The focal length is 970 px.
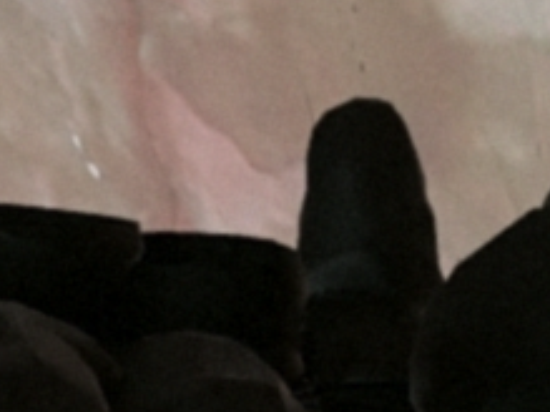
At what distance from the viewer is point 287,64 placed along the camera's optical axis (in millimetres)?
213

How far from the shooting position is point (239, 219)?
0.26 m

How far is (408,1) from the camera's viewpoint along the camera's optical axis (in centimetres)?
18.5

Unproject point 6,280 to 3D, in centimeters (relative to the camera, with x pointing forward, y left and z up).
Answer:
(7.0, 2.0, -0.5)

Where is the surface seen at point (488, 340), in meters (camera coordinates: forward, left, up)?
(0.058, -0.012, -0.008)

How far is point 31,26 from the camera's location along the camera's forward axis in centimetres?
26.6

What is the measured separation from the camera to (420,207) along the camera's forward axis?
133 millimetres

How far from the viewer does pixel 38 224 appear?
0.231ft

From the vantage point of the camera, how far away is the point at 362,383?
12.4 cm

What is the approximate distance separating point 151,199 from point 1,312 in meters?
0.22

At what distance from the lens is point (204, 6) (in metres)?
0.22

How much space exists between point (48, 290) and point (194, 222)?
0.20 metres

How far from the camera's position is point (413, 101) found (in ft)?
0.65

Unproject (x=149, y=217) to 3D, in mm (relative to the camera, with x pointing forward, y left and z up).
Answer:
(284, 37, -3)
